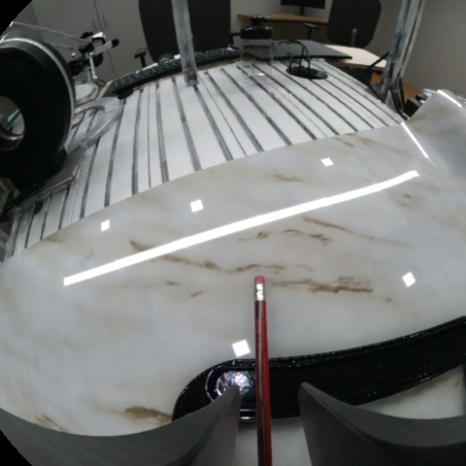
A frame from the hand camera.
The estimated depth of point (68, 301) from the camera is 0.161m.
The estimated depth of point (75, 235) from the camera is 0.201m.
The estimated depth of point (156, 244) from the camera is 0.196m.
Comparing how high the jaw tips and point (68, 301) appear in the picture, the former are lower.
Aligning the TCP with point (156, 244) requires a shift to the left.
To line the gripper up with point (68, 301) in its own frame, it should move 0.198m to the left and 0.015m down.
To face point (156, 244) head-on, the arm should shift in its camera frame up.
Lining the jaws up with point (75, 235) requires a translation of 0.221m to the left and 0.037m up.
